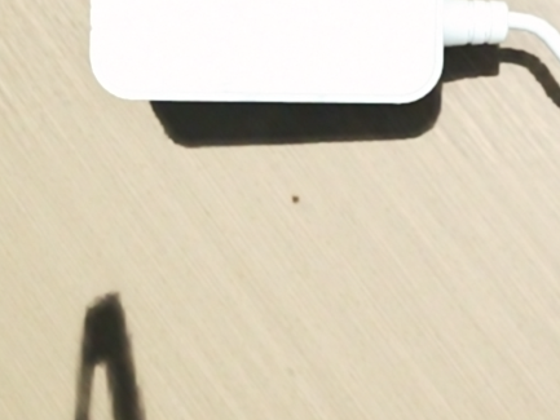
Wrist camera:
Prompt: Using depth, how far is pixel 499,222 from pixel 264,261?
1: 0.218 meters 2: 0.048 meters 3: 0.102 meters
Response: 2

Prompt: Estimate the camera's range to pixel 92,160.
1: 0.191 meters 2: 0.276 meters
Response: 2

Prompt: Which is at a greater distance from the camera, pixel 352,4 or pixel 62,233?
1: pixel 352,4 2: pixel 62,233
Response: 2

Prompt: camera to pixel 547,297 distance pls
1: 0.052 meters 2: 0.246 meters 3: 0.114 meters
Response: 2

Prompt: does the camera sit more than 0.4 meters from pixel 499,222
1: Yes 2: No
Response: 2

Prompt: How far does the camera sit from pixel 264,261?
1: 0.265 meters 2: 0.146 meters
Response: 1

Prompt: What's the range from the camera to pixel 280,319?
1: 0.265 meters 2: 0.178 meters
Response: 1

